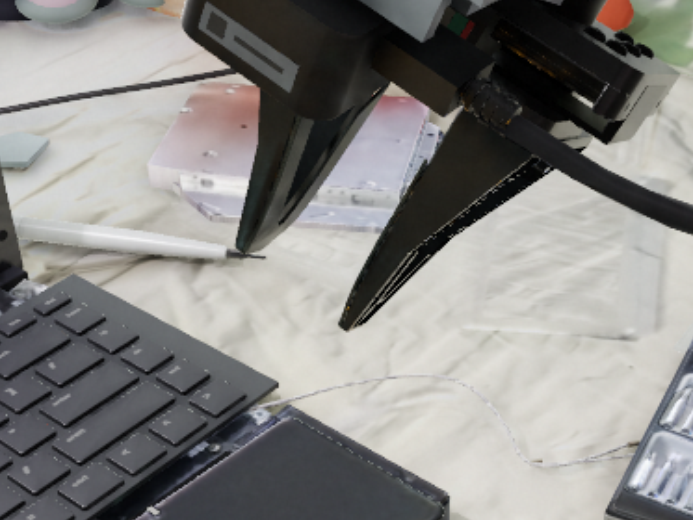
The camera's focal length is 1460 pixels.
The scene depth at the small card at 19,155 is 73.1 cm.
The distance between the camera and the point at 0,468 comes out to 51.0 cm.
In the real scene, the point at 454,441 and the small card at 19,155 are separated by 30.1 cm, point to point.
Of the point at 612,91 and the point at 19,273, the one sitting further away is the point at 19,273.
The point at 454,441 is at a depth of 54.8 cm.
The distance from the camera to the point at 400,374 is 58.4 cm.
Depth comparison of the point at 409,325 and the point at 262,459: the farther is the point at 409,325.
